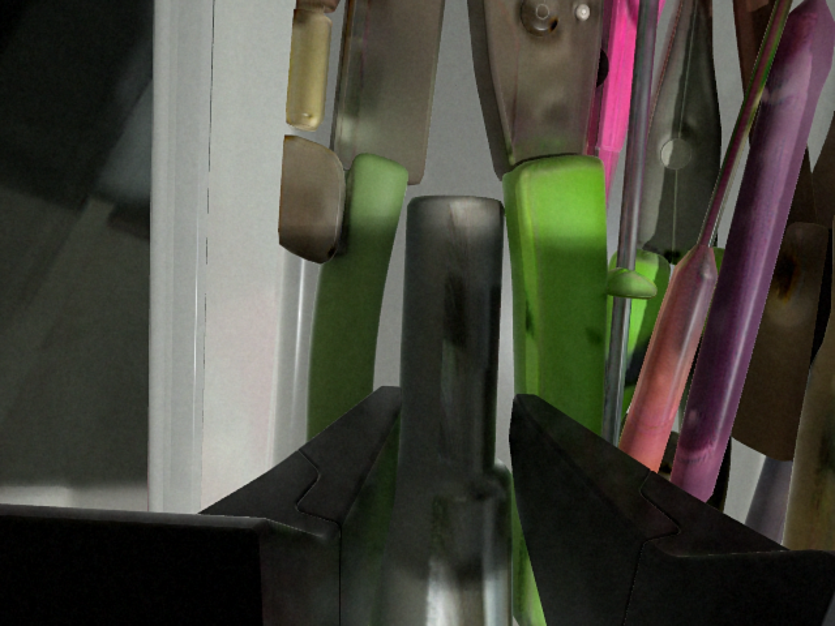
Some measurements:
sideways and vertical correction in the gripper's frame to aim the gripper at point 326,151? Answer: 0.025m to the left, 0.049m up
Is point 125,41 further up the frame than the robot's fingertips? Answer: yes
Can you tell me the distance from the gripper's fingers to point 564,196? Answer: 0.047m
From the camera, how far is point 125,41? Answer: 0.118m
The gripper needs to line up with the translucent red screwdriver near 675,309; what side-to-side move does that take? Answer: 0.048m to the right
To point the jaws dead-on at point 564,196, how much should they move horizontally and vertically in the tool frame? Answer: 0.020m to the right, 0.041m up
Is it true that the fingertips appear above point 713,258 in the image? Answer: no
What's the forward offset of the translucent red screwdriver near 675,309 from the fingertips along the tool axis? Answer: 0.018m
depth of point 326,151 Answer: 0.107m
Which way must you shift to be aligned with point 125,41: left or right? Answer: left
